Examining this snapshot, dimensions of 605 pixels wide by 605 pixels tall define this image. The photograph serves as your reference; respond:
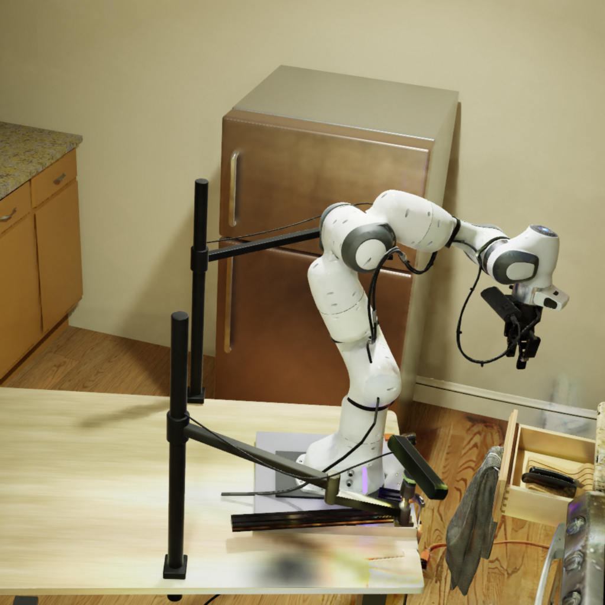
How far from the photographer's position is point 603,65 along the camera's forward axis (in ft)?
11.71

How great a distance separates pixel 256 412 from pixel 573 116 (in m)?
1.79

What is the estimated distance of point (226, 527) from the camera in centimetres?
231.5

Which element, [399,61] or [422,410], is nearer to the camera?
[399,61]

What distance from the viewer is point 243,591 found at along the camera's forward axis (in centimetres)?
216.0

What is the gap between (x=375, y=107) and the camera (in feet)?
11.33

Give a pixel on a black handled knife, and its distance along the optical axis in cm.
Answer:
(567, 487), 259.3 cm

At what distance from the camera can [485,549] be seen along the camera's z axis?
2784mm

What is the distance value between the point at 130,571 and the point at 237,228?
1543 mm

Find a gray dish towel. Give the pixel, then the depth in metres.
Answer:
[464,542], 2.815 metres

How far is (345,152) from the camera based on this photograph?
10.529 feet

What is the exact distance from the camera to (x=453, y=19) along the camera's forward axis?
363.8 centimetres

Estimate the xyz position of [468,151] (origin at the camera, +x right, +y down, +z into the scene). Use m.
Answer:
(0.647, -0.588, 3.854)

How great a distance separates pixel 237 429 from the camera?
2.65 m

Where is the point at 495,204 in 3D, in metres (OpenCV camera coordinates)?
(0.765, -0.388, 3.925)

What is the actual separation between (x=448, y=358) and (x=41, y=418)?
2148 millimetres

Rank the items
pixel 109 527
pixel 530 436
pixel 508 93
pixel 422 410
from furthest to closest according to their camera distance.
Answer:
pixel 422 410
pixel 508 93
pixel 530 436
pixel 109 527

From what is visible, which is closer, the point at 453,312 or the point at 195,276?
the point at 195,276

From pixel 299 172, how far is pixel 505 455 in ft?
3.95
